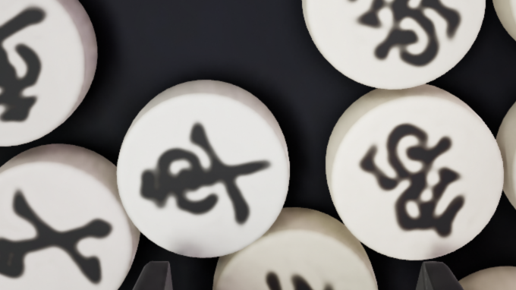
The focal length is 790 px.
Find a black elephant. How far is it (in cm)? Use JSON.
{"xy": [426, 147], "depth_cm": 11.9}
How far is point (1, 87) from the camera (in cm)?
11.7
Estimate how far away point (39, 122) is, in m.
0.118
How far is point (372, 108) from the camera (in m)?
0.119
